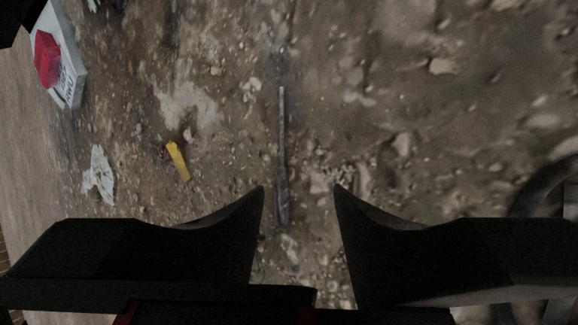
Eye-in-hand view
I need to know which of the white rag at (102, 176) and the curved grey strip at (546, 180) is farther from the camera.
The white rag is farther.
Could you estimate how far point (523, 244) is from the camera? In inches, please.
Around 1.1 inches.
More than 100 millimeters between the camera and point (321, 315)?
nope
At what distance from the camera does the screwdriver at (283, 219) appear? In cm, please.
That's 31.8 centimeters.
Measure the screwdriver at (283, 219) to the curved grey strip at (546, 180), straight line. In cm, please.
About 31.3 centimeters.
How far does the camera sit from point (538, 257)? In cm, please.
Looks like 2.8 centimeters.
